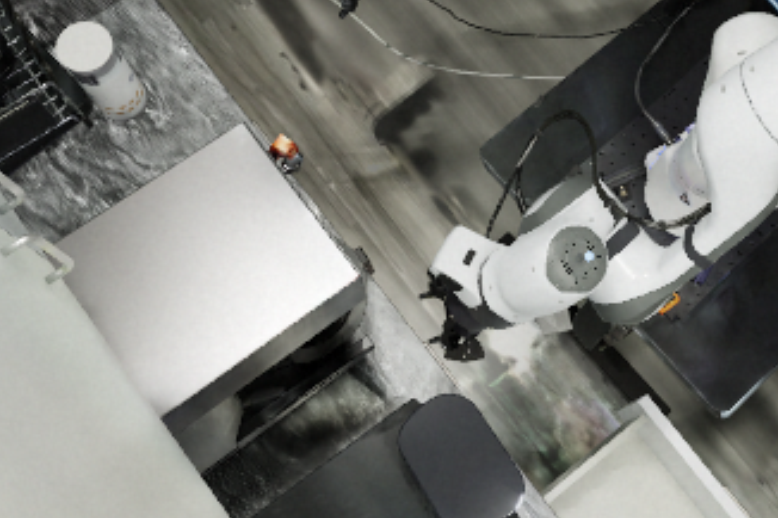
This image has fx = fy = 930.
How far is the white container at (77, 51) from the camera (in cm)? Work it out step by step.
Actual size: about 7.3 cm
Opposite edges: (83, 87), (123, 55)
Apparent size = sqrt((123 - 83)^2 + (87 - 55)^2) = 51 px
Distance = focal length * actual size / apparent size = 930 * 7.3 / 51 = 133.1 cm
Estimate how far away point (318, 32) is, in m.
2.411
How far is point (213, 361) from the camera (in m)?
0.945
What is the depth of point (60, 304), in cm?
84.7
